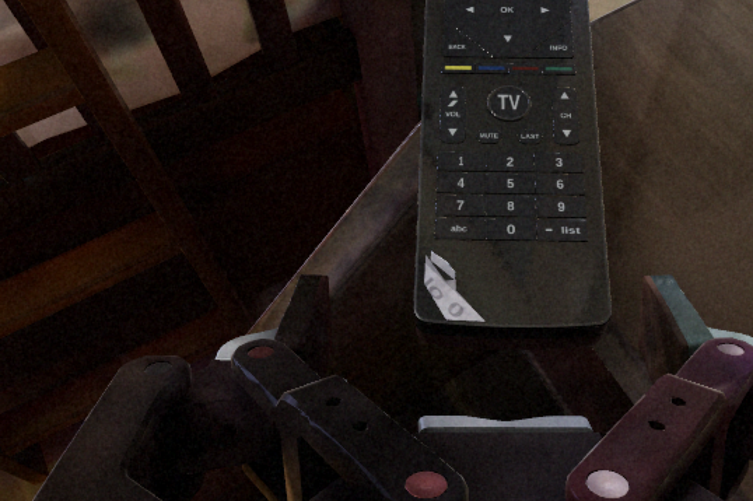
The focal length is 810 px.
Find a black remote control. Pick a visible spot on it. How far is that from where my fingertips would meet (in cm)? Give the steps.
Where the fingertips would meet: at (484, 294), depth ≈ 21.6 cm
Black remote control: at (507, 114), depth ≈ 24.1 cm
Forward = object depth - fingertip depth = 24.1 - 21.6 = 2.5 cm
Right of the fingertips ≈ 0.8 cm
Down from the fingertips ≈ -5.1 cm
Distance = √(forward² + right² + down²) = √(2.5² + 0.8² + (-5.1)²) = 5.7 cm
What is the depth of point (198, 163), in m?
1.13
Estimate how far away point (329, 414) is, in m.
0.13
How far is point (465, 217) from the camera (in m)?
0.22
